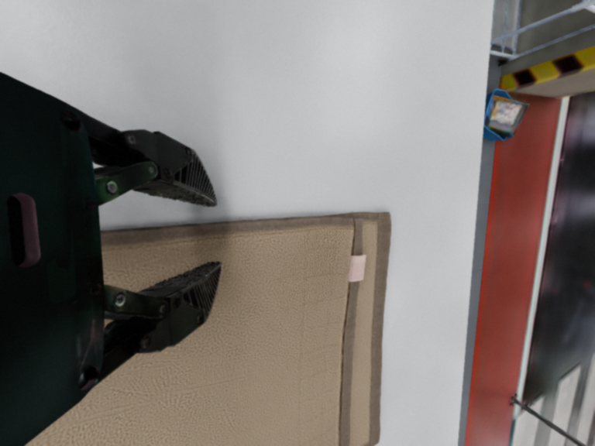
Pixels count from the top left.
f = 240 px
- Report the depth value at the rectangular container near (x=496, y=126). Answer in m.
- It's 1.498 m away.
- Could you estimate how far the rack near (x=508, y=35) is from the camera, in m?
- 1.177 m, roughly.
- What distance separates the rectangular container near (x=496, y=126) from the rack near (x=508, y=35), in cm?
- Approximately 49.4 cm.
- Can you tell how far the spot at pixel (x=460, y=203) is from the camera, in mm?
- 337 mm.
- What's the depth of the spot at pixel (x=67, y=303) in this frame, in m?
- About 0.061 m.
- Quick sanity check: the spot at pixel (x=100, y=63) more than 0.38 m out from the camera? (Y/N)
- N
